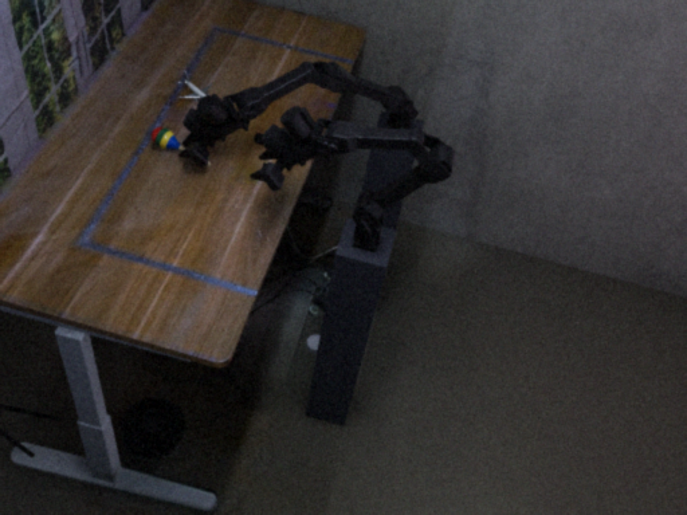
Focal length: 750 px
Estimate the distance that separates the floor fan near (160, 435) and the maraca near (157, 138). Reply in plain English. approx 0.96 metres
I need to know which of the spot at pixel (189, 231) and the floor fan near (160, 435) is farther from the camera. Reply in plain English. The floor fan near (160, 435), by depth.
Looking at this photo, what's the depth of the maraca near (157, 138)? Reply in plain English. Approximately 2.10 metres.
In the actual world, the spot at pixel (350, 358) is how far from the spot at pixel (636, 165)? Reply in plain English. Estimated: 1.36 metres.
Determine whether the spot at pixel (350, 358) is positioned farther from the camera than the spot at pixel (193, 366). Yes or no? No.
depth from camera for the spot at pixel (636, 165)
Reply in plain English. The depth is 2.81 metres.
